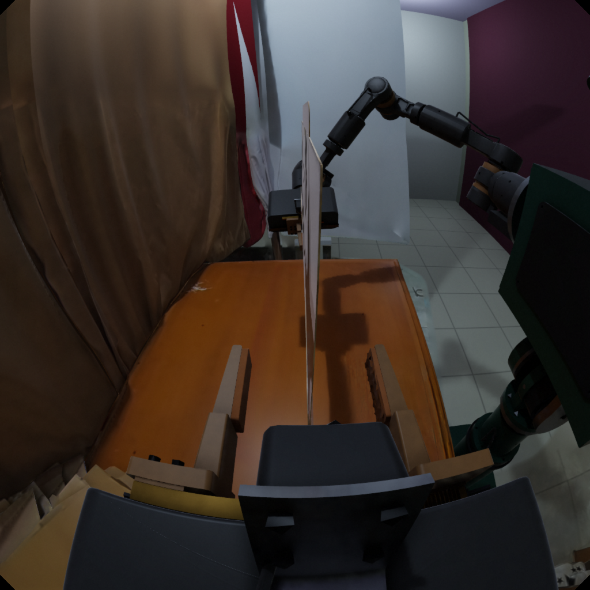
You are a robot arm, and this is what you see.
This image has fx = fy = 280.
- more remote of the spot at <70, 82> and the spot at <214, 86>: The spot at <214, 86>.
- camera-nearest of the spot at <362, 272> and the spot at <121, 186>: The spot at <121, 186>.
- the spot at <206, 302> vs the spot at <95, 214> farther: The spot at <206, 302>.
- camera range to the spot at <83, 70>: 33 centimetres.
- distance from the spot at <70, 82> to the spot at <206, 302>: 74 centimetres.
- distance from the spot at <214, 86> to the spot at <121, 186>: 57 centimetres.
